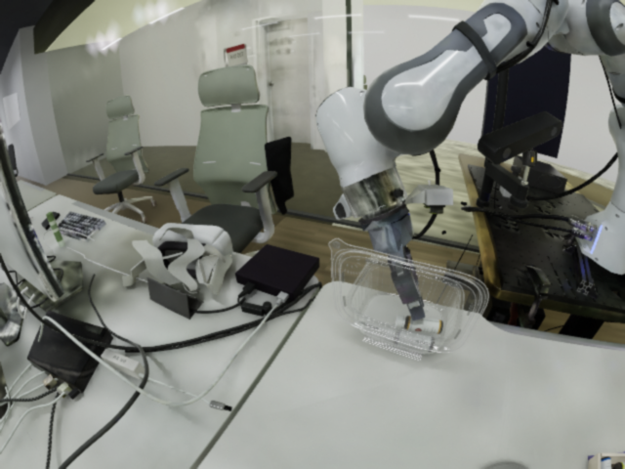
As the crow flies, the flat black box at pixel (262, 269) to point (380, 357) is 11.0 in.
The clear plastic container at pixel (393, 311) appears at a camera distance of 12.7 in.
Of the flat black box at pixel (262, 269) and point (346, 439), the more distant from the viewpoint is the flat black box at pixel (262, 269).
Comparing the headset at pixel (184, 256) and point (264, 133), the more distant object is point (264, 133).
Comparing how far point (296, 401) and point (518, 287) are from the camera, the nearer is point (296, 401).
